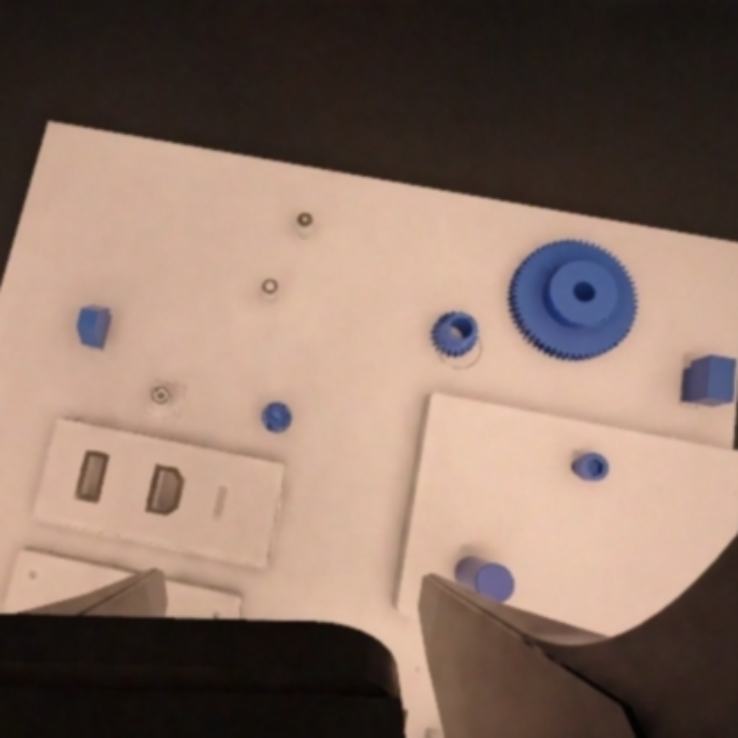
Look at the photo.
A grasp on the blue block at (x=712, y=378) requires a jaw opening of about 2.6 cm.
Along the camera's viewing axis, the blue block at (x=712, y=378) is 32.5 cm out.
